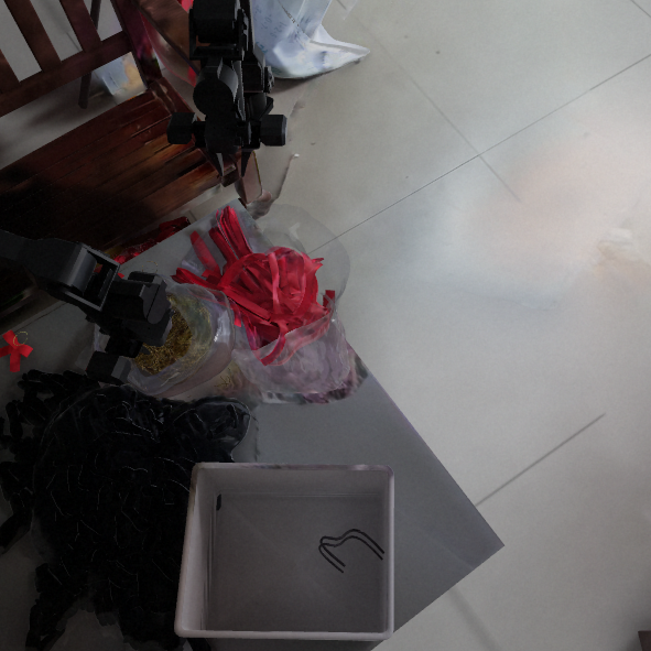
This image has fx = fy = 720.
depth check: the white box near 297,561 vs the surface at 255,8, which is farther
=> the surface at 255,8
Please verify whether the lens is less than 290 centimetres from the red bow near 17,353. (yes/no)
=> yes
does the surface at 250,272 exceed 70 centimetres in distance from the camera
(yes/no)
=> yes
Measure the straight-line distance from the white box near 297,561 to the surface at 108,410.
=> ~38.3 centimetres
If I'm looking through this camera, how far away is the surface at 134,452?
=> ~113.7 centimetres
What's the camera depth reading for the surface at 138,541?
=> ~110.8 centimetres
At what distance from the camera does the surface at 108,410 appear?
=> ~114.5 centimetres
